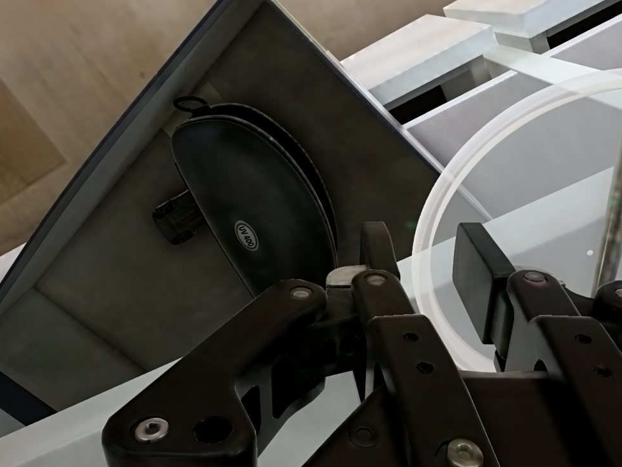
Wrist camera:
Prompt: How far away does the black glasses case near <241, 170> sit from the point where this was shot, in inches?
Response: 12.0in

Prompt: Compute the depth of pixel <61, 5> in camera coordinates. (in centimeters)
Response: 71.4cm

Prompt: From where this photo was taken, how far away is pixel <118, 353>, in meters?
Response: 0.448m

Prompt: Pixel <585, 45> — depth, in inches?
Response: 13.7in

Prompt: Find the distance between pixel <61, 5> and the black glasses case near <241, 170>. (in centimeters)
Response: 58.4cm

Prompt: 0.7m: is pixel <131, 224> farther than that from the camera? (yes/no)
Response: no

